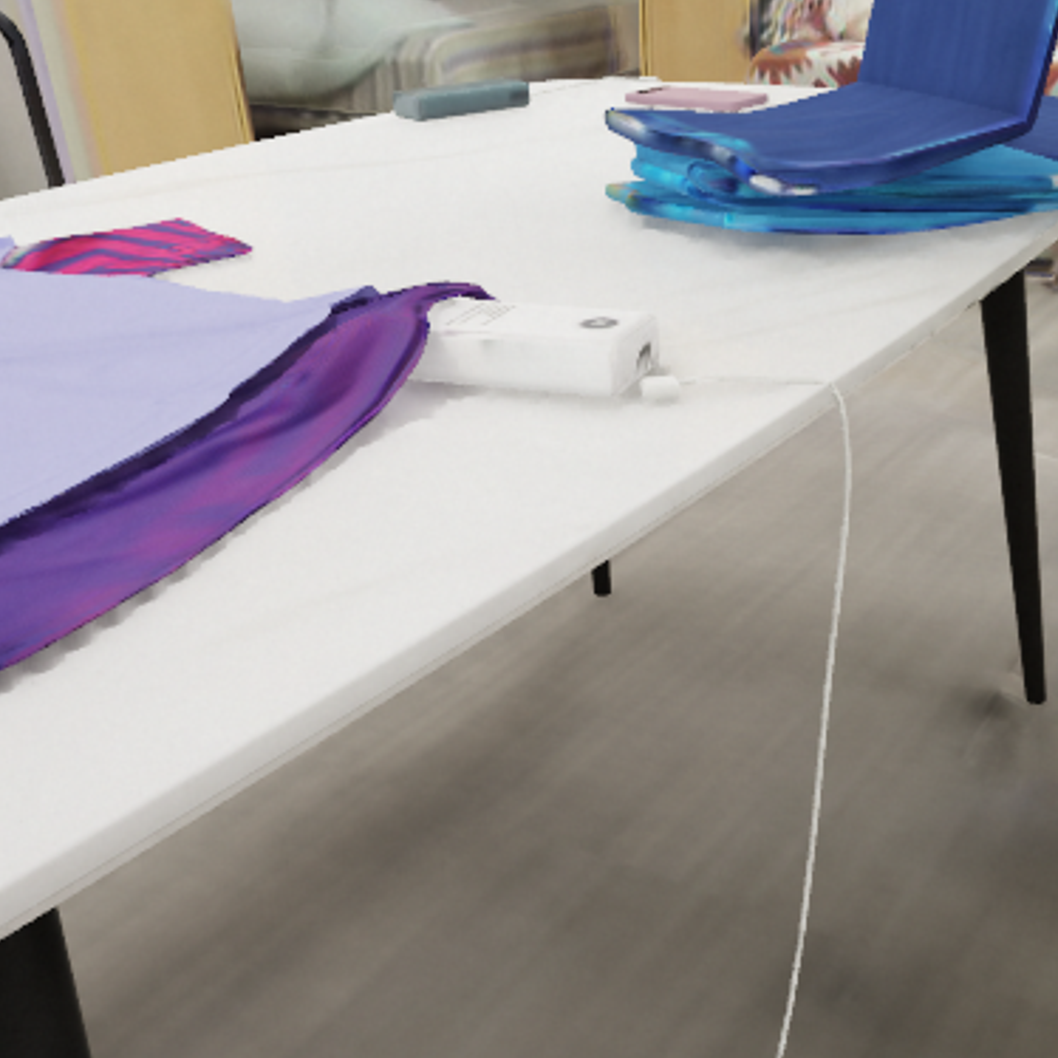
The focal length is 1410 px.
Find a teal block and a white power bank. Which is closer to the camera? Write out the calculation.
Teal block: pixel (428, 100), depth ≈ 155.1 cm
White power bank: pixel (476, 349), depth ≈ 75.5 cm
Comparison: 75.5 < 155.1
Closer: white power bank
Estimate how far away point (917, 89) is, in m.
1.132
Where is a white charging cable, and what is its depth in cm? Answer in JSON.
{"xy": [657, 391], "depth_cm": 73.8}
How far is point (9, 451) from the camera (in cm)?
66.8
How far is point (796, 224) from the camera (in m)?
1.015
